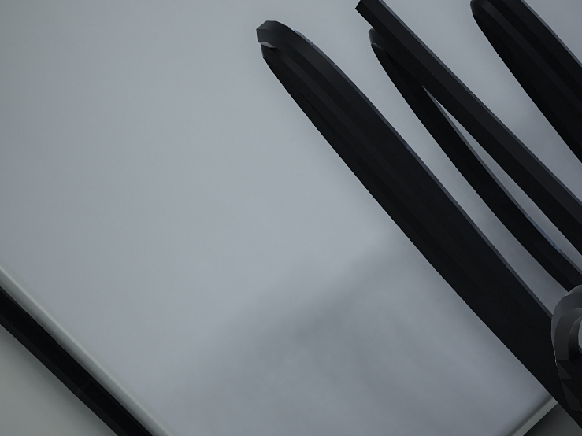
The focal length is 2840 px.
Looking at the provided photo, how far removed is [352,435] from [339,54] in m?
0.09

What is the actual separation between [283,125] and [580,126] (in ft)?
0.25

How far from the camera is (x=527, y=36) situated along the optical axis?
1.900ft

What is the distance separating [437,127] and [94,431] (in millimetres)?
101

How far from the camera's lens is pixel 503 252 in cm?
62.0

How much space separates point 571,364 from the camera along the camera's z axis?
0.56m

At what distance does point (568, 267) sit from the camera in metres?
0.60

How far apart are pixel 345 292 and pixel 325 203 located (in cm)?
2.1

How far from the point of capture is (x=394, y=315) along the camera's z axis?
61.6cm

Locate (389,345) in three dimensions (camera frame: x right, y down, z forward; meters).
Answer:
(0.021, 0.027, 0.613)

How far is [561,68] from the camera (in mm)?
577

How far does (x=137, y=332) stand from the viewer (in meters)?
0.61

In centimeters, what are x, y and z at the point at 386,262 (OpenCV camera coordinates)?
(2.1, 1.0, 62.0)

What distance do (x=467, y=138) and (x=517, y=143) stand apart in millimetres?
55

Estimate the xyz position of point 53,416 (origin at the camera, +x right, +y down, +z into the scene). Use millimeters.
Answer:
(-52, 44, 624)

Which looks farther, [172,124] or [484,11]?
[172,124]

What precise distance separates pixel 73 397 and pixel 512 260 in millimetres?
101

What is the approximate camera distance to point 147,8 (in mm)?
641

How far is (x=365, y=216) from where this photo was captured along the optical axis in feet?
2.04

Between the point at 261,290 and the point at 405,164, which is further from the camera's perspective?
the point at 261,290

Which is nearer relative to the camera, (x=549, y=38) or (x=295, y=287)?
(x=549, y=38)
